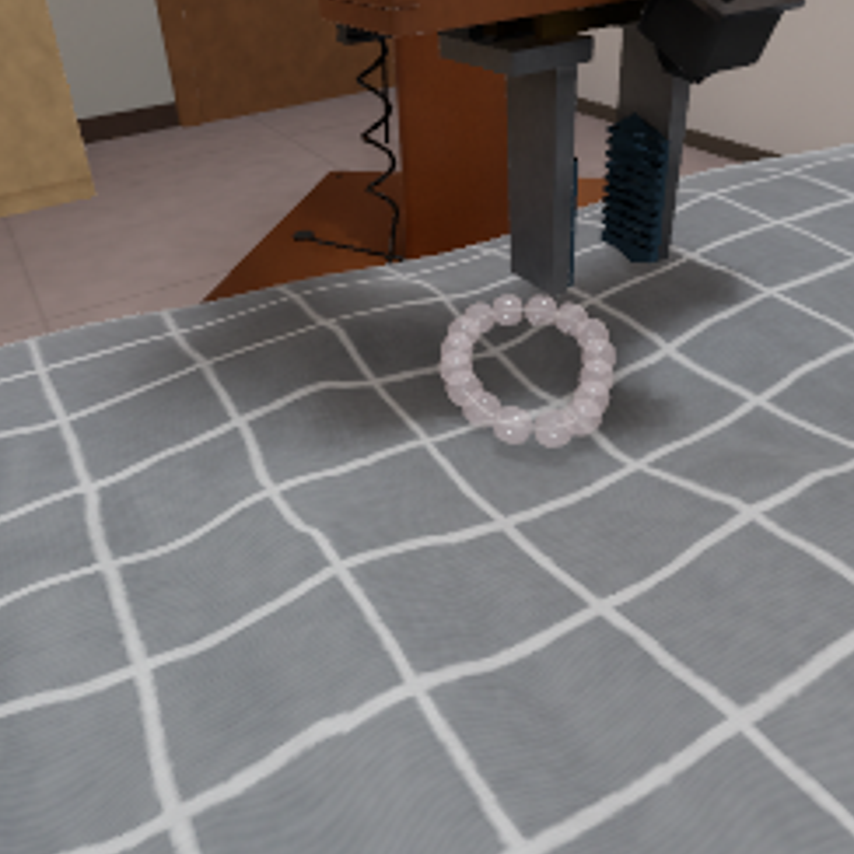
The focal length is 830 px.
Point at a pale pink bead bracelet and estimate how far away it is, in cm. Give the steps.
Location: (589, 404)
Endpoints: (441, 362), (611, 378)
Span in pixels = sqrt((611 - 441)^2 + (378 - 362)^2) = 171 px
True span: about 5.4 cm
Distance = focal length * true span / span in pixels = 830 * 5.4 / 171 = 26.2 cm
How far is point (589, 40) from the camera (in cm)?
21.5
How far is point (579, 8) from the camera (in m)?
0.211
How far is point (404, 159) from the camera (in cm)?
87.1
